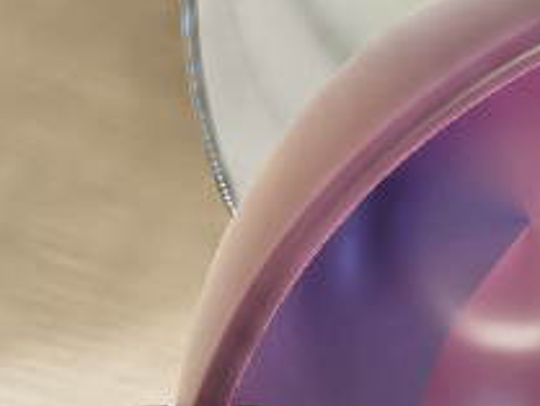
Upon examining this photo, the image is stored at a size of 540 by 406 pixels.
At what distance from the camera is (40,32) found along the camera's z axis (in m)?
0.26

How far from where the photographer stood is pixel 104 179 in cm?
27.9

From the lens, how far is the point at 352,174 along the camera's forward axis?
0.10m

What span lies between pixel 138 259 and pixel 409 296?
4.66 inches

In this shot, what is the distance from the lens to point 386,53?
0.12m

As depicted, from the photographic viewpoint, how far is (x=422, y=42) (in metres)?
0.11

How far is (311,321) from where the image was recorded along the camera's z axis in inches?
6.57

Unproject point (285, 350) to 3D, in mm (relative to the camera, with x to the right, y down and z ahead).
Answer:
(2, 17, 162)

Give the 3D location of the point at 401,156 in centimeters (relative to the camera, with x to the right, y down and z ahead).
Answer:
(0.9, -0.3, 10.3)

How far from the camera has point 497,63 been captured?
10.1 cm

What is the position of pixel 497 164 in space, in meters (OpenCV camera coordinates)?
(0.028, -0.005, 0.176)

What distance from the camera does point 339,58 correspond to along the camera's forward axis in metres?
0.26

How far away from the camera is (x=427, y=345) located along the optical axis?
18.1cm
